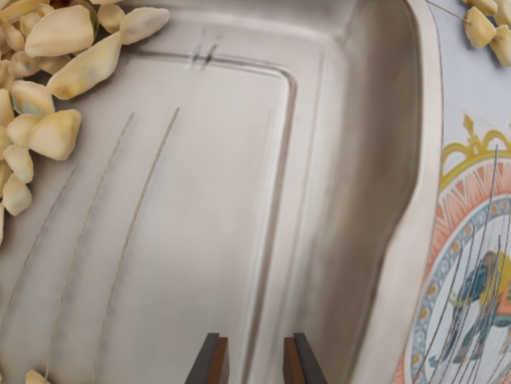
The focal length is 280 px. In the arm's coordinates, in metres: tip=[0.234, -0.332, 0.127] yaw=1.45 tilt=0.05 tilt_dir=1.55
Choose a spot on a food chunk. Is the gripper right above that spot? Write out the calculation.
Food chunk: at (56, 145)
Where the gripper would land: (250, 301)
Gap right in the picture: about -0.101 m
Gap up in the picture: about 0.079 m
Picture right, in the arm's axes = (cos(yaw), sin(yaw)) = (cos(1.45), sin(1.45)) = (0.121, 0.993)
Picture up, in the arm's axes = (-sin(yaw), cos(yaw)) = (-0.993, 0.121)
Move = gap right * picture right + gap up * picture up = -0.101 * (0.121, 0.993) + 0.079 * (-0.993, 0.121) = (-0.091, -0.091) m
New position = tip + move = (0.234, -0.332) + (-0.091, -0.091) = (0.143, -0.423) m
Length of the move = sqrt((-0.091)^2 + (-0.091)^2) = 0.129 m
Lined up (within 0.02 m)? 0.129 >= 0.02, so no
